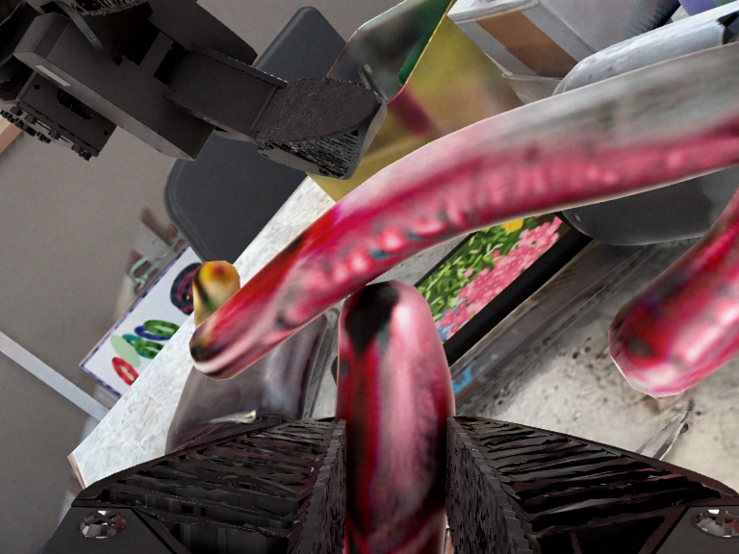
Q1. What's the depth of the pinkish-red bent handle near (658, 342) in this frame (cm)? Roughly is fine. Format: JSON
A1. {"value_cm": 13}

Q2. What's the depth of the spot at (589, 340) in this frame (cm)? Roughly is fine. Format: JSON
A2. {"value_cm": 42}

Q3. What's the depth of the spot at (156, 496) in this frame (cm)? Roughly is fine. Format: JSON
A3. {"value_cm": 10}

